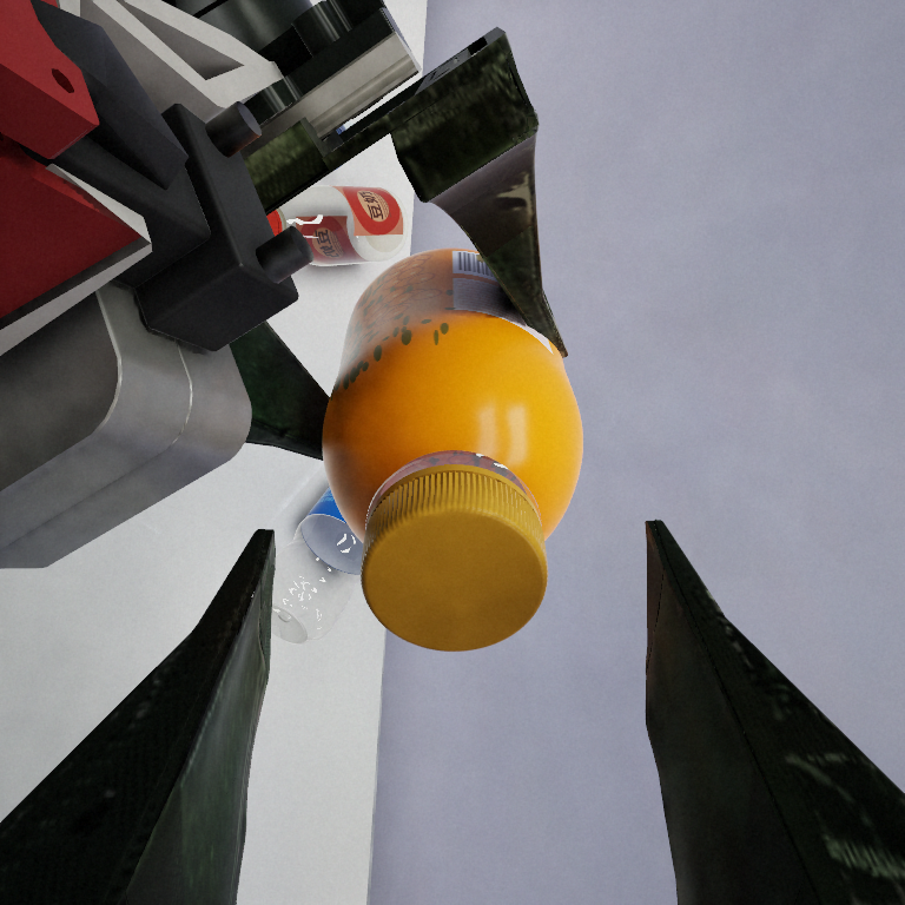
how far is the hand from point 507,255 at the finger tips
The gap is 2.7 in.

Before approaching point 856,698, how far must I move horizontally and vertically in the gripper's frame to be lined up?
The gripper should go 9.6 in right and 11.1 in down.

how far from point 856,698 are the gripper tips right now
Around 17.3 in to point 856,698.

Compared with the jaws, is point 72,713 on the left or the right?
Left, I think.

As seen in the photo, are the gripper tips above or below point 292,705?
In the photo, the gripper tips are above point 292,705.

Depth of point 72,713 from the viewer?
Estimated at 18.9 in.

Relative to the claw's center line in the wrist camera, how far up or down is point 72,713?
10.7 in down in the tool frame.

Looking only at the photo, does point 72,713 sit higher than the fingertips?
No.

